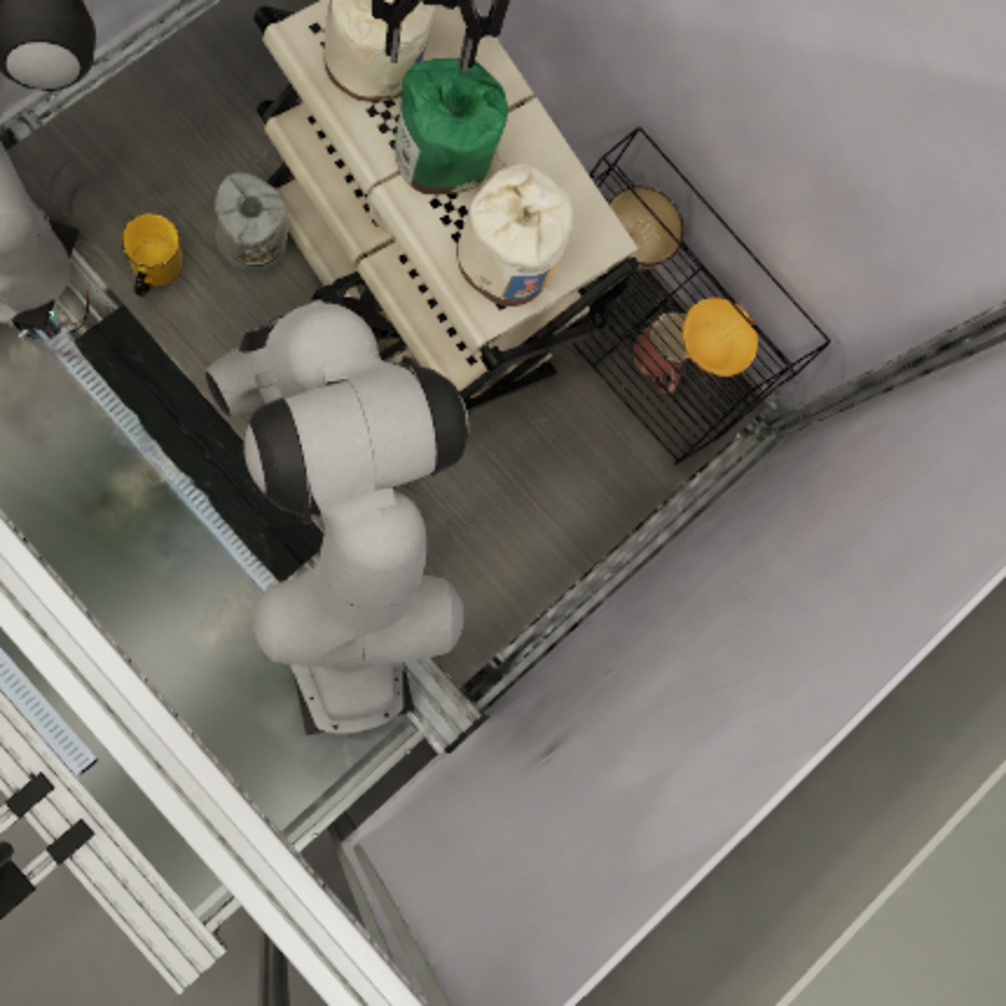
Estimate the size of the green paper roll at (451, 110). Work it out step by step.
Physical size ≈ 14.7 cm
Edge pixels: (451, 59), (451, 194)
Size in the image = 194 - 59 = 135 px
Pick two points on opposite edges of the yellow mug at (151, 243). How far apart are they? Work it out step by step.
Physical size ≈ 10.8 cm
Edge pixels: (143, 213), (162, 284)
Size in the image = √((162 - 143)² + (284 - 213)²) = 73 px
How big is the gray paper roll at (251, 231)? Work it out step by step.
Physical size ≈ 14.2 cm
Edge pixels: (251, 176), (251, 270)
Size in the image = 270 - 176 = 94 px
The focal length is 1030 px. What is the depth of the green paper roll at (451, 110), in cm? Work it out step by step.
Distance = focal length × physical size / size in the image = 1030 × 14.7 / 135 = 112.2 cm
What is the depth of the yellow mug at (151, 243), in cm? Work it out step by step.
Distance = focal length × physical size / size in the image = 1030 × 10.8 / 73 = 152.4 cm
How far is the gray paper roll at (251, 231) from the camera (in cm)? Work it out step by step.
Distance = focal length × physical size / size in the image = 1030 × 14.2 / 94 = 155.6 cm
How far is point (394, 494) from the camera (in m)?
1.011
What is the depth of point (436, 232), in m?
1.242
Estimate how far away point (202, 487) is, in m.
1.595
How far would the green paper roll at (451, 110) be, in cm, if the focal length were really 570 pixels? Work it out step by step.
Distance = focal length × physical size / size in the image = 570 × 14.7 / 135 = 62.1 cm
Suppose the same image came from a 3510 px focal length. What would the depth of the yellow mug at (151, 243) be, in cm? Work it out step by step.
Distance = focal length × physical size / size in the image = 3510 × 10.8 / 73 = 519.3 cm
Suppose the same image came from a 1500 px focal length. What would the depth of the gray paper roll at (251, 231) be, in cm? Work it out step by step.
Distance = focal length × physical size / size in the image = 1500 × 14.2 / 94 = 226.6 cm
